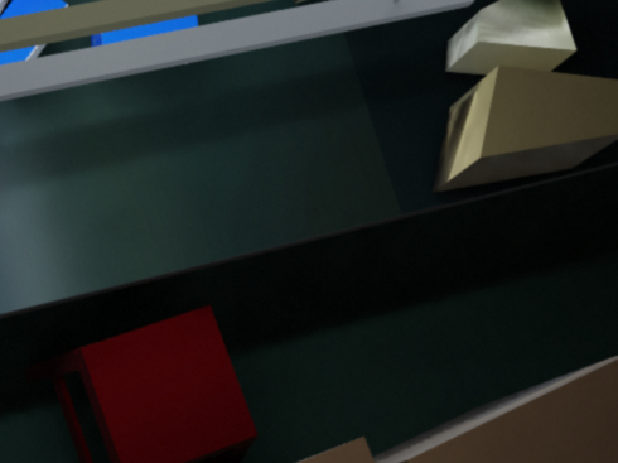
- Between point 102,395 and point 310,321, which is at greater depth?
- point 310,321
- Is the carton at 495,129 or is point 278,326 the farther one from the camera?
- point 278,326
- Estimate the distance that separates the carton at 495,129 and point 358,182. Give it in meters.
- around 0.32 m
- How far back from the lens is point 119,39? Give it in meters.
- around 3.01 m
